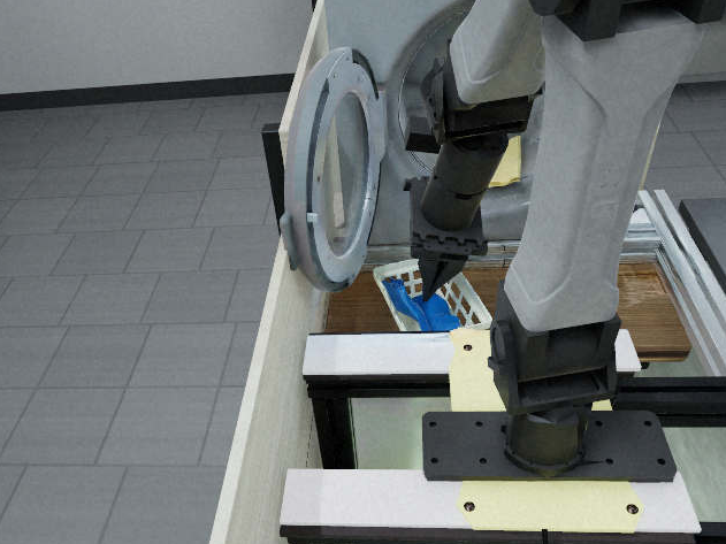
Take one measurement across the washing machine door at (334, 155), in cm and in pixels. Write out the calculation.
True size ≈ 23.3 cm
Opposite edges: (315, 288), (350, 48)
Size in the image = √((350 − 315)² + (288 − 48)²) = 243 px
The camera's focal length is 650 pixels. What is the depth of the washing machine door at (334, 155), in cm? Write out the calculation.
Depth = focal length × true size ÷ size in the image = 650 × 23.3 ÷ 243 = 62.3 cm
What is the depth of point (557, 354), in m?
0.463
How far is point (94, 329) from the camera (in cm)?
229.0
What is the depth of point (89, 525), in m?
1.706
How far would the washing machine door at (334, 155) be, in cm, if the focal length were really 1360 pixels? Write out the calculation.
Depth = focal length × true size ÷ size in the image = 1360 × 23.3 ÷ 243 = 130.4 cm
